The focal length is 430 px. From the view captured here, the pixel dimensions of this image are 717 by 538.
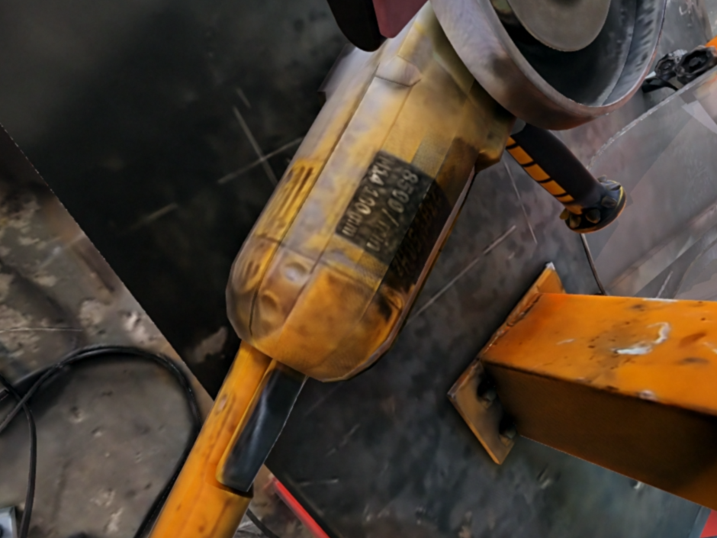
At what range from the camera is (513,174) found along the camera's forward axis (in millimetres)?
413

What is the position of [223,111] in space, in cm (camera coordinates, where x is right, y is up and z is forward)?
(-8.5, 10.0, 27.0)

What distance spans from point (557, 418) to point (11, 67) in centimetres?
41.9

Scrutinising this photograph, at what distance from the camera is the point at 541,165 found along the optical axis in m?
0.341

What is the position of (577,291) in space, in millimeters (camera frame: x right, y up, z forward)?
(240, -24, 466)

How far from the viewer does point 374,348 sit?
8.71 inches

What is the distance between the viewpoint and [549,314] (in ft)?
1.237

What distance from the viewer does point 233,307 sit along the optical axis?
222 millimetres

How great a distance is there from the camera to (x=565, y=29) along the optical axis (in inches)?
9.75

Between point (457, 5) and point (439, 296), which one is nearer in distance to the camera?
point (457, 5)

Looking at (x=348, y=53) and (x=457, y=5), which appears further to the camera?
(x=348, y=53)

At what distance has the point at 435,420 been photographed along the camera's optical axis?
1.174ft

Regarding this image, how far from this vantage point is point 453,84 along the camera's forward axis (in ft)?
0.760

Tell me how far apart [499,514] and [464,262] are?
0.238m

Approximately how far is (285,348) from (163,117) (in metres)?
0.157

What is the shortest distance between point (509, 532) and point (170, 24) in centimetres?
49.4

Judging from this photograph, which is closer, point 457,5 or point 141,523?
point 457,5
